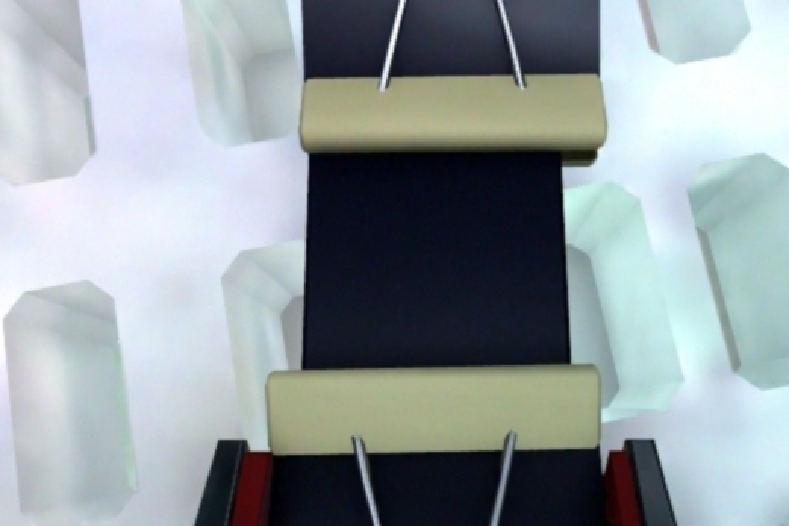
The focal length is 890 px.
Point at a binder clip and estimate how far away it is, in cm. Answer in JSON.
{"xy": [426, 431], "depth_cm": 11.1}
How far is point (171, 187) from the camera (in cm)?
15.6
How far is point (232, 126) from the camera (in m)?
0.187
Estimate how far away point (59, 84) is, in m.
0.196
